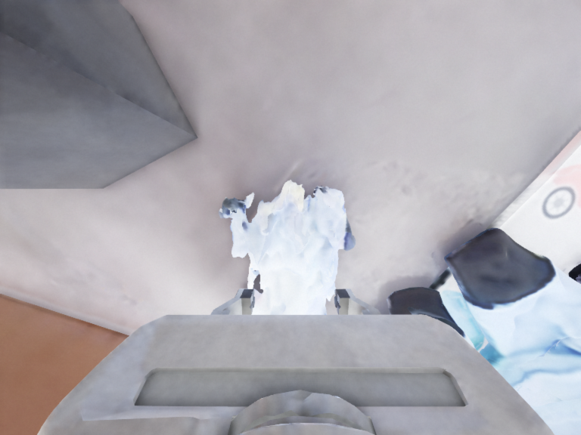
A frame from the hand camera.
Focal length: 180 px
Measure the light blue glove at (302, 266) to the spot at (262, 350), straight line. I need it in centimeters. Round it.
=> about 10 centimetres
Identify the one closer to the camera: the spot at (30, 175) or the spot at (449, 322).
=> the spot at (30, 175)
depth of the spot at (370, 381)
I need it in centimeters. Round it.
=> about 8 centimetres
How far back from the lens is the light blue glove at (302, 266) in centimeters? Round it.
=> about 19 centimetres
Length of the straight line joining the spot at (30, 175) and the spot at (43, 345) in centimeters? Round it.
=> about 22 centimetres
What distance separates the spot at (43, 345) from the camera in centimeters? Round it.
=> about 21 centimetres
